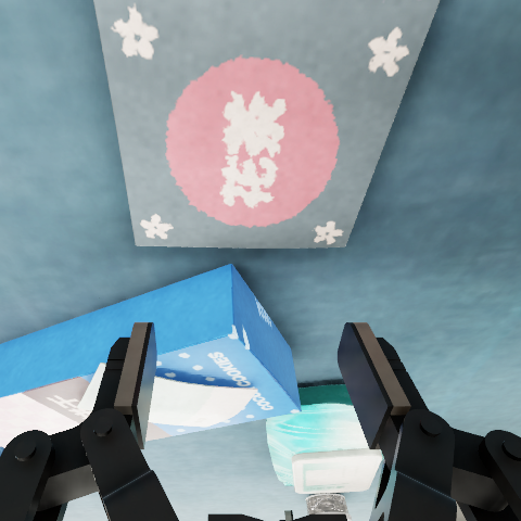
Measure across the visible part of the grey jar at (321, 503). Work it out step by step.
Physical size ≈ 5.4 cm
Edges: (306, 503), (345, 503)
Size in pixels = 345 - 306 = 39 px
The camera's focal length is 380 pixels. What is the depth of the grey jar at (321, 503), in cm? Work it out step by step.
Depth = focal length * physical size / size in pixels = 380 * 5.4 / 39 = 52.6 cm
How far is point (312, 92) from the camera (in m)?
0.121
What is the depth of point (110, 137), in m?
0.151
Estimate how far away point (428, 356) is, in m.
0.270
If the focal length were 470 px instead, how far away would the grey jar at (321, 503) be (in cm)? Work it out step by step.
Depth = focal length * physical size / size in pixels = 470 * 5.4 / 39 = 65.1 cm
